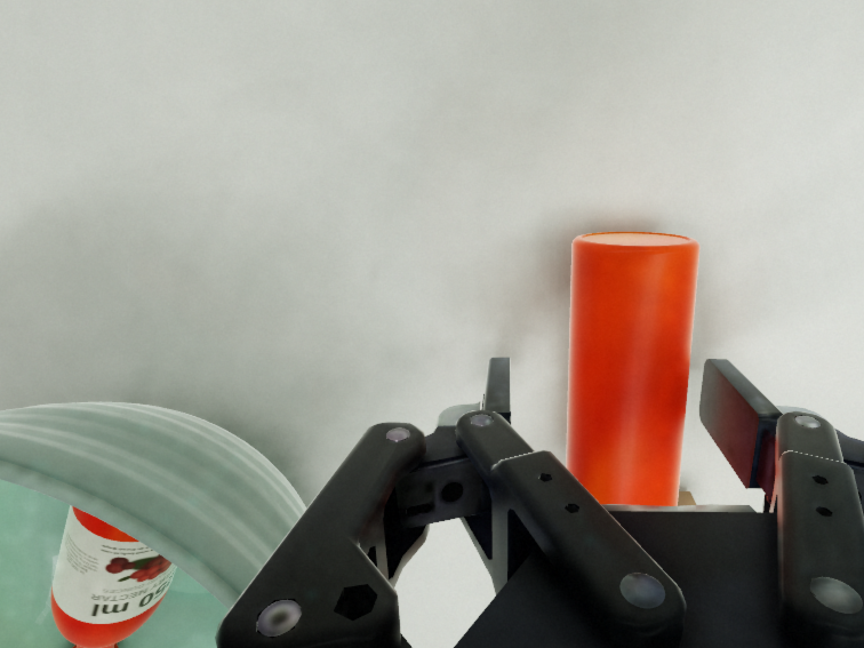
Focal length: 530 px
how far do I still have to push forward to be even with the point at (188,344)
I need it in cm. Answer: around 1.6 cm
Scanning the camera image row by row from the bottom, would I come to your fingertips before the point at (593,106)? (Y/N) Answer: Y
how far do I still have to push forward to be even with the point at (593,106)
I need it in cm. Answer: around 1.3 cm
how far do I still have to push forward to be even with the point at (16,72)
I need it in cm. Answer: around 1.7 cm
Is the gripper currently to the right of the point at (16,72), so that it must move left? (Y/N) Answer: Y
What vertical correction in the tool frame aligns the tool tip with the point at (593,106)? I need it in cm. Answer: 8.4 cm up
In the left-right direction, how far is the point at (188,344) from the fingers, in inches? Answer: 5.7 in to the left
